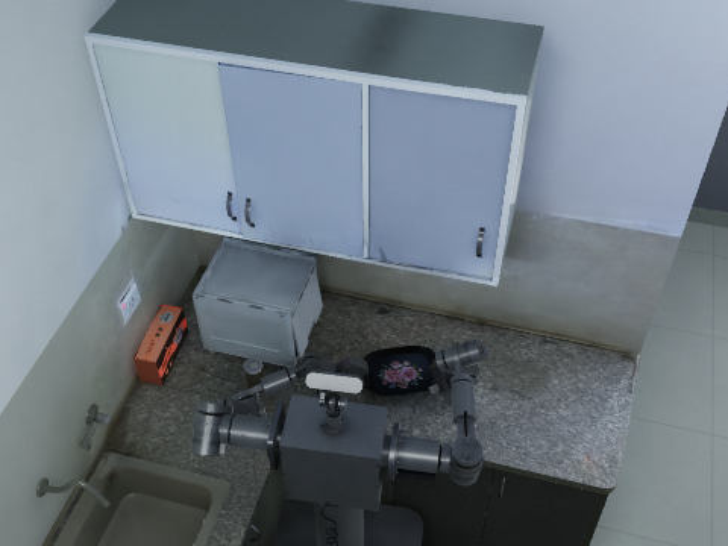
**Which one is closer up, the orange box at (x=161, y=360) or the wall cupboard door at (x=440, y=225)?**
the wall cupboard door

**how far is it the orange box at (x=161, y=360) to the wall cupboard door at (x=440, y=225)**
approx. 3.9ft

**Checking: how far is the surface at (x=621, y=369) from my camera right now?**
approx. 10.5ft

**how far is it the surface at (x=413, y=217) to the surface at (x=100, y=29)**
approx. 3.4ft

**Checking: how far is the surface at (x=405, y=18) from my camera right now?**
approx. 8.1ft

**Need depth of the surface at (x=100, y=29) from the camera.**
approx. 8.0ft

